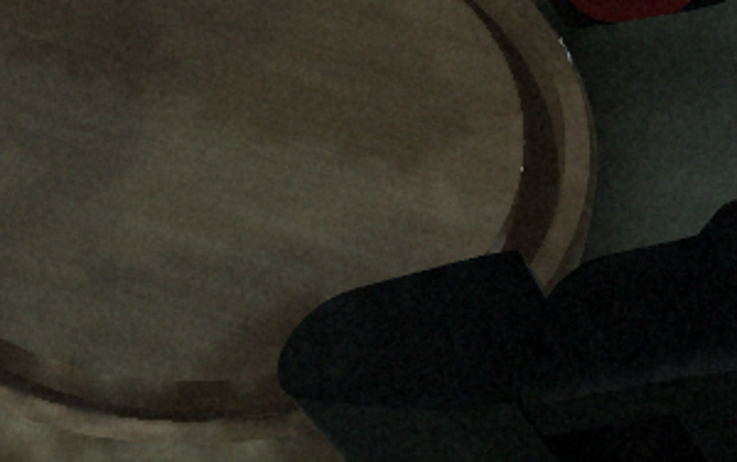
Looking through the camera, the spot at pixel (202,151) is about 41.5 cm away.
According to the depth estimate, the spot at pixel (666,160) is 44.4 cm from the camera.
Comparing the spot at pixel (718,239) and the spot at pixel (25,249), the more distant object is the spot at pixel (25,249).
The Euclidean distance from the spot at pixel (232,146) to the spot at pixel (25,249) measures 5.0 cm.
